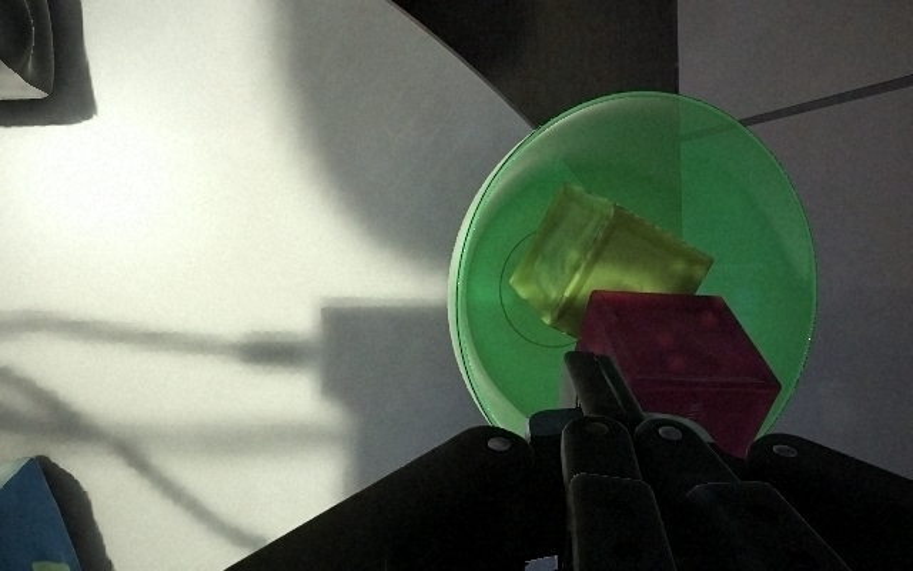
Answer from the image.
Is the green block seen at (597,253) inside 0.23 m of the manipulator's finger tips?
Yes.
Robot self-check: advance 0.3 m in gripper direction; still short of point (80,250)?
No.
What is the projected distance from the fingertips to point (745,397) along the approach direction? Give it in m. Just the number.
0.056
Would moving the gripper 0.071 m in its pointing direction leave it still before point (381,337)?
Yes.
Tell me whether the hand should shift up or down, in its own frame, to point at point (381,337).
down
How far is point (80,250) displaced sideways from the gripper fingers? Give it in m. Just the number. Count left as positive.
+0.179
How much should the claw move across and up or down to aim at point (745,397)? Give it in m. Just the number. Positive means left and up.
-0.067, -0.031
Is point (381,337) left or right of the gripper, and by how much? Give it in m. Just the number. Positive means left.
+0.065
